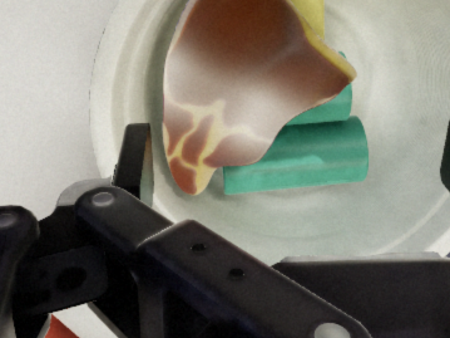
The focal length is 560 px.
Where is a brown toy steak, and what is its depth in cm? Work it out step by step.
Pixel: (256, 47)
Endpoints: (163, 125), (299, 11)
Span in the image = sqrt((299 - 163)^2 + (125 - 11)^2) = 177 px
Real span ≈ 6.5 cm
Distance = focal length * real span / span in the image = 560 * 6.5 / 177 = 20.6 cm
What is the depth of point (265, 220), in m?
0.246
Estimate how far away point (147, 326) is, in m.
0.101
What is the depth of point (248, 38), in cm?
20.0
